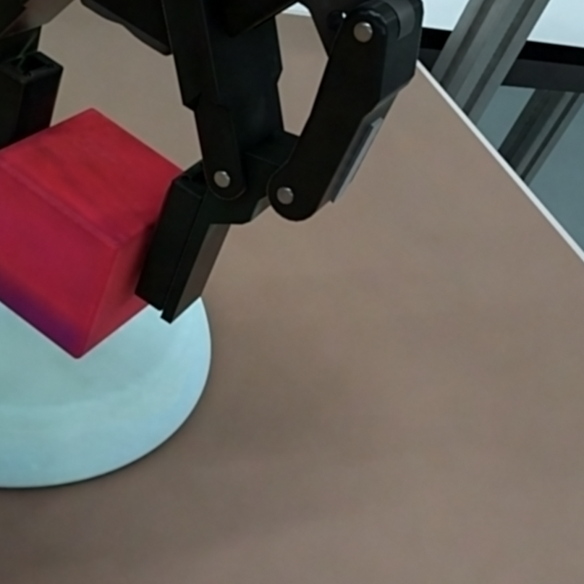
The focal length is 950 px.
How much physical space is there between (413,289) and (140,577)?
0.242 meters

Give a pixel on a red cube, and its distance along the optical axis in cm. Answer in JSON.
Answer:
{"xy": [51, 188], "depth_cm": 27.6}

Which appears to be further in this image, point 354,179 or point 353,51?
point 354,179

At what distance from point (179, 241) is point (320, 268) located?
0.229 meters

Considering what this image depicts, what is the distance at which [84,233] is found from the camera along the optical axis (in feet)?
0.893

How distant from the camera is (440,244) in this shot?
22.01 inches

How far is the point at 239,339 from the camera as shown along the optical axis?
0.437 metres

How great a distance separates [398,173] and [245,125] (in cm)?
36.0

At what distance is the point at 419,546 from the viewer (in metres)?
0.388

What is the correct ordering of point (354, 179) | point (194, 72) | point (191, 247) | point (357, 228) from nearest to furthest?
1. point (194, 72)
2. point (191, 247)
3. point (357, 228)
4. point (354, 179)

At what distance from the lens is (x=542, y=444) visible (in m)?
0.462

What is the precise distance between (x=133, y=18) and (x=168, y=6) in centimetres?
1.8

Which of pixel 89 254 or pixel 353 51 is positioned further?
pixel 89 254

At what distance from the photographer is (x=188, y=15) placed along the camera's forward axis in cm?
23.3

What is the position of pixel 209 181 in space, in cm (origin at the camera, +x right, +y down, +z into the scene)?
(-2.2, -3.0, 25.6)

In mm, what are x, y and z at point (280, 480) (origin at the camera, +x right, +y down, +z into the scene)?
(-5, 76, 386)

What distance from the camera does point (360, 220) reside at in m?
0.546

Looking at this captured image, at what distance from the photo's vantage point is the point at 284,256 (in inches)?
19.49
